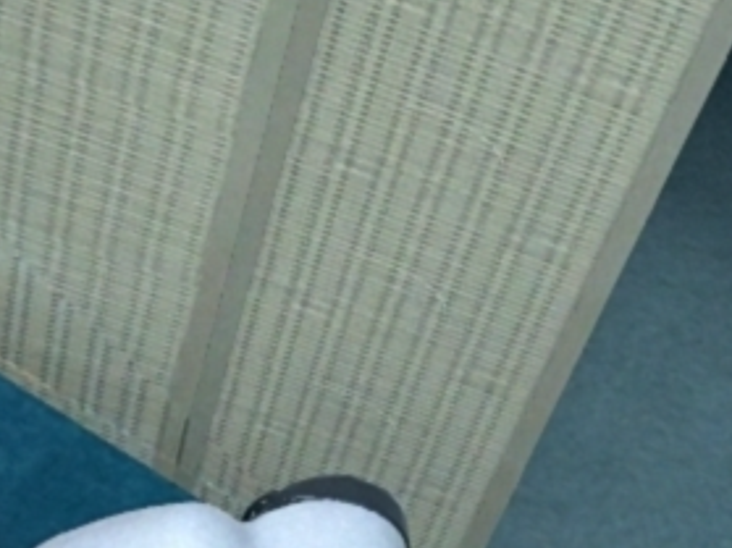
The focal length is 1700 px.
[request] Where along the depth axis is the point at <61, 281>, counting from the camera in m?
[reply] 2.52 metres
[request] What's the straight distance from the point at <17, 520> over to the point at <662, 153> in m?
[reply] 0.89 metres
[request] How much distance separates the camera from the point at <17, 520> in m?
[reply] 2.00 metres
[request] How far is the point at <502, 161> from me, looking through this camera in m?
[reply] 2.18 metres
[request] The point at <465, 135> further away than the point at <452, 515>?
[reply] no
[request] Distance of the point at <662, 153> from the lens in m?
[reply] 2.09 metres
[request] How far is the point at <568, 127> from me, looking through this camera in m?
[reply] 2.11 metres
